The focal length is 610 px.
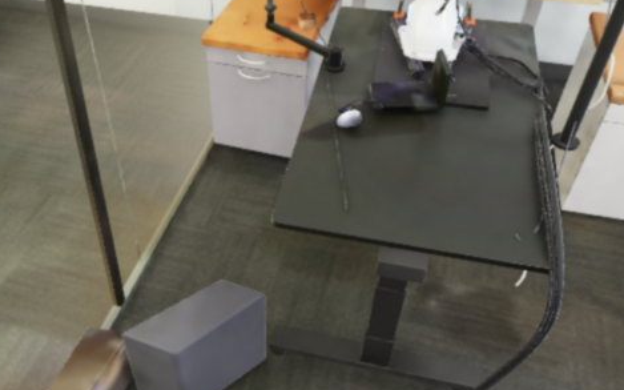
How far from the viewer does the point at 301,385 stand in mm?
1806

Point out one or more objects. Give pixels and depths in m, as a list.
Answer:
- carton (89, 362): 1.607 m
- grey case (229, 338): 1.633 m

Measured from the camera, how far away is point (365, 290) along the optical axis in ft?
6.822

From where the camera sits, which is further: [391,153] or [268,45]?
[268,45]

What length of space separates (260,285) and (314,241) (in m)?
0.282

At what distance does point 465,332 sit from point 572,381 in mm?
322

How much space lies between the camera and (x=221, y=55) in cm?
228.8

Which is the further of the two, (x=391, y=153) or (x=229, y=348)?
(x=229, y=348)

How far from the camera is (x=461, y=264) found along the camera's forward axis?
7.182 feet

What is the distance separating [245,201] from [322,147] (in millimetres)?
906

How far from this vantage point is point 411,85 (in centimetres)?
168.1

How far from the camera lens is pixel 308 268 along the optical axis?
84.19 inches

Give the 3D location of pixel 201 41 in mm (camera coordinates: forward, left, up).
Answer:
(2257, 411, 567)

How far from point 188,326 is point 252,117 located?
111.1 centimetres

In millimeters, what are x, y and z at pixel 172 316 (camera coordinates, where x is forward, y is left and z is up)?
(1569, 367, -318)

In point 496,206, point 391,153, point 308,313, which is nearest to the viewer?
point 496,206

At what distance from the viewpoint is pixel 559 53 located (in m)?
2.971

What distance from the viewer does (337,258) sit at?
2177mm
